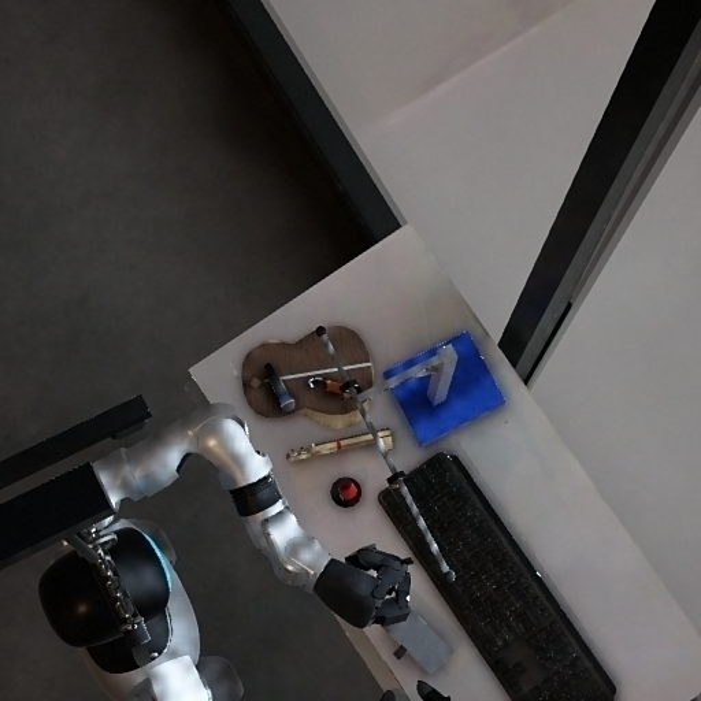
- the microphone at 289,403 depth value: 2.45m
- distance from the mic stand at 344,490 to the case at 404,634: 0.22m
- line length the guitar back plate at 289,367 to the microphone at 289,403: 0.06m
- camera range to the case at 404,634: 2.36m
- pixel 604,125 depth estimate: 1.76m
